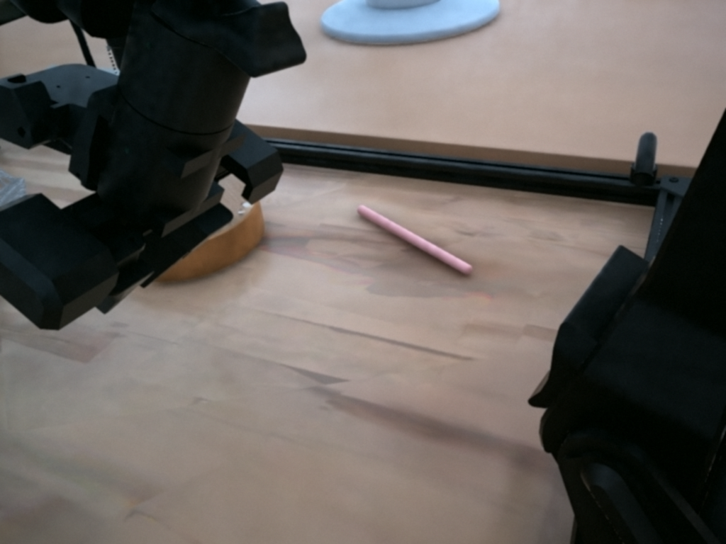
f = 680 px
What's the z-distance of the pink stick near [459, 265] from the camera? Roughly is fine.
0.55 m
What's the z-distance of the point at [627, 387] from the camera? Roughly is fine.
0.22 m
What's the z-distance of the point at [566, 100] from the camera? Roughly is fine.
0.80 m
What's the z-distance of the point at [713, 163] from the camera? Roughly is fine.
0.18 m
What's the z-distance of the point at [510, 535] from the camera? Roughly is fine.
0.36 m
What's the z-distance of the point at [524, 113] from the camera? Roughly is fine.
0.78 m
how far away is the point at [320, 34] from the pink stick near [459, 265]
Roughly is fine.
0.72 m
